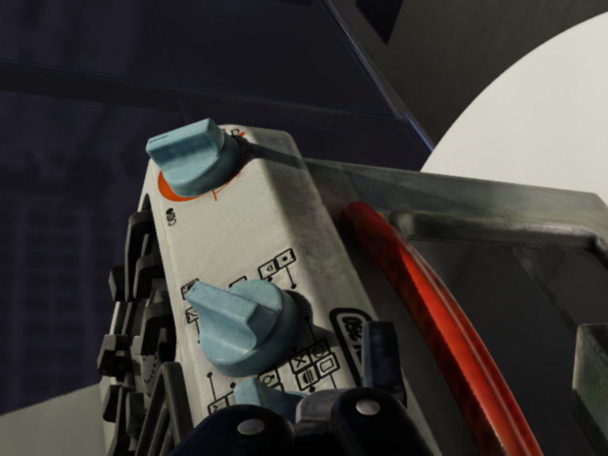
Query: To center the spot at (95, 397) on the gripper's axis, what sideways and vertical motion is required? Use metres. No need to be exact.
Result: 0.20 to the left, 0.18 down
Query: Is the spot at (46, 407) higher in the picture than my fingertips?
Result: no
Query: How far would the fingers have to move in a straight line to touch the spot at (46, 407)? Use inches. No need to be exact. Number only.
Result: 16
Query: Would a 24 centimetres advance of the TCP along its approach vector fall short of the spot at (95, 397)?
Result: yes
